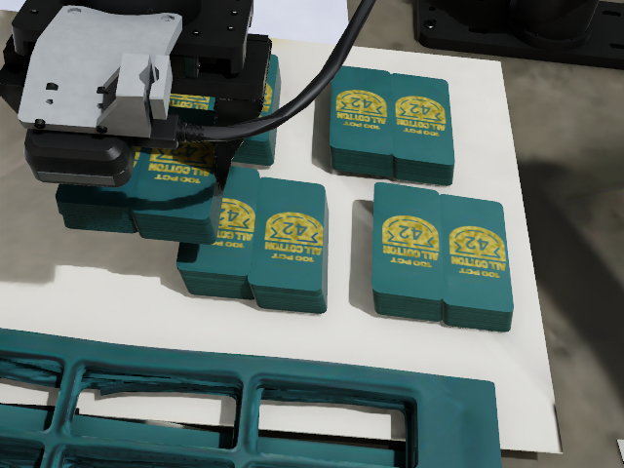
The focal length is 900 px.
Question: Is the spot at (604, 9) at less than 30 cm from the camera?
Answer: No.

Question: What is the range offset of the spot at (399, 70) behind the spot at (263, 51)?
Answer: Roughly 20.2 cm.

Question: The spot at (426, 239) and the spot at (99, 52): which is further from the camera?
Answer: The spot at (426, 239).

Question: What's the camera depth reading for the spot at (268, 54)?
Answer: Roughly 43.1 cm.

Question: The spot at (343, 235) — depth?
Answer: Roughly 53.8 cm.

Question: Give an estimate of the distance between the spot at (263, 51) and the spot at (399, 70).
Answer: Roughly 22.1 cm.

